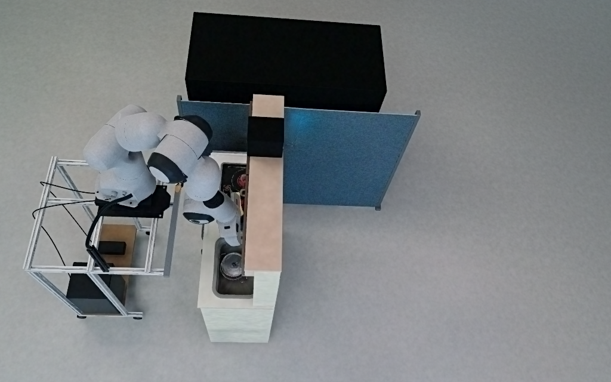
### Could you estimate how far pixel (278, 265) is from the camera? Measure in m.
1.50m

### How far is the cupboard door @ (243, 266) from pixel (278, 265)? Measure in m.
0.11m

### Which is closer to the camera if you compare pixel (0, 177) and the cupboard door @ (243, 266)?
The cupboard door @ (243, 266)

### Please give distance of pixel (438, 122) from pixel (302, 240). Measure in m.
1.20m

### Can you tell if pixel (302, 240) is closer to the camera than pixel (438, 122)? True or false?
True

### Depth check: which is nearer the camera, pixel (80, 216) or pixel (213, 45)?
Pixel (213, 45)

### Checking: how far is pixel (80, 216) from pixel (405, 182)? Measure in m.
1.80m

